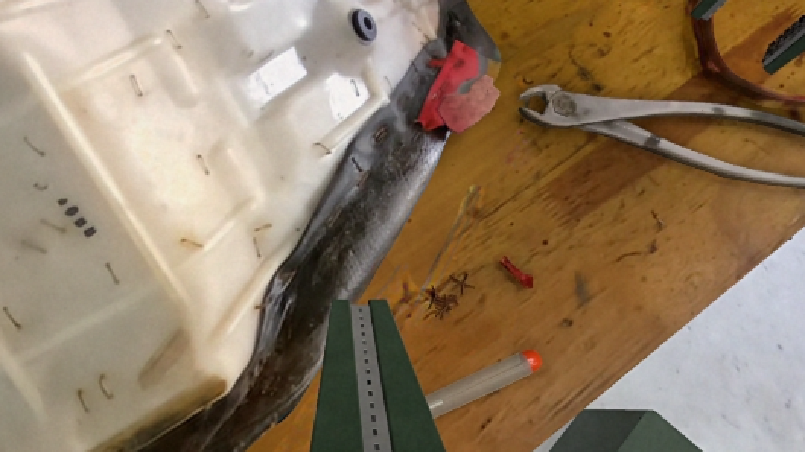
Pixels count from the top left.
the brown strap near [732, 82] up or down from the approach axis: up
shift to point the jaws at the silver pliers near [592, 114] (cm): right 16, up 2
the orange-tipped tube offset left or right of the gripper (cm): right 11
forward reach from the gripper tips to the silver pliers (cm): 26
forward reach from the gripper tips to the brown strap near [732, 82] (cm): 27
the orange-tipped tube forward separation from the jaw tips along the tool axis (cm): 18
